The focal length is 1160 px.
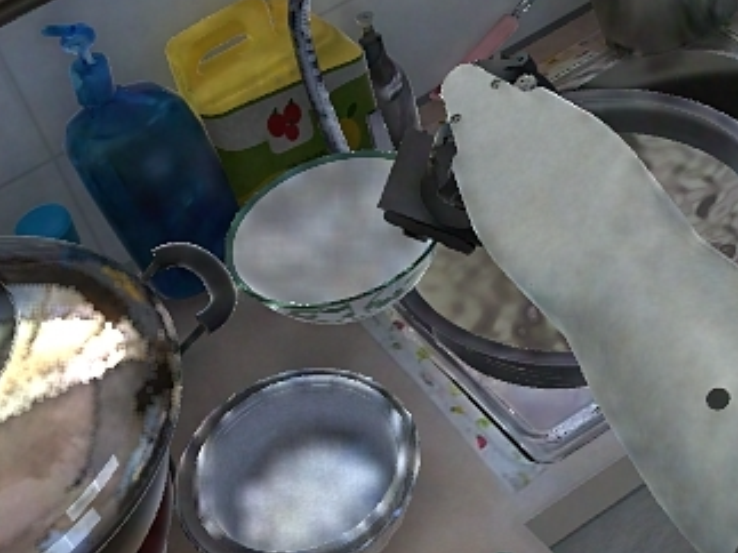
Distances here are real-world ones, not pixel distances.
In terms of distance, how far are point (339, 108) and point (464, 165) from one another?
1.378 ft

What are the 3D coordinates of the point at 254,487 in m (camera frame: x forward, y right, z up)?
(0.892, -0.089, -0.163)

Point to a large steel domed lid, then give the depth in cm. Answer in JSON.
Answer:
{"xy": [39, 378], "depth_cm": 70.3}

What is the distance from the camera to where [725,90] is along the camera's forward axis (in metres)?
1.214

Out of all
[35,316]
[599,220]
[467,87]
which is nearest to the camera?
[599,220]

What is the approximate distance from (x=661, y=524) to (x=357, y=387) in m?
0.302

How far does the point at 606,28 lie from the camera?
1.201 meters

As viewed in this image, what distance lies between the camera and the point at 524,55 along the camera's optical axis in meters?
0.698

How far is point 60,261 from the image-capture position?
0.794 m

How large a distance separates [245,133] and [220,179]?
0.049 meters

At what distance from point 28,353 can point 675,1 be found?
0.740 metres

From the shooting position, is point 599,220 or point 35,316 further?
point 35,316

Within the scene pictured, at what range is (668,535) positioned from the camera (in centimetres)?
100.4

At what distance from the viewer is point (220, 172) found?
1043 millimetres

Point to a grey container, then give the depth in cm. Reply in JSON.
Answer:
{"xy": [618, 7], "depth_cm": 116.4}

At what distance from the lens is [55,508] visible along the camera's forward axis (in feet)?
2.187

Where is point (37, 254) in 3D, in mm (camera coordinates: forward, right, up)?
(801, -232, 15)

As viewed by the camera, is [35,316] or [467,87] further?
[35,316]

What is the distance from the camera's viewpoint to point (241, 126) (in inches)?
40.26
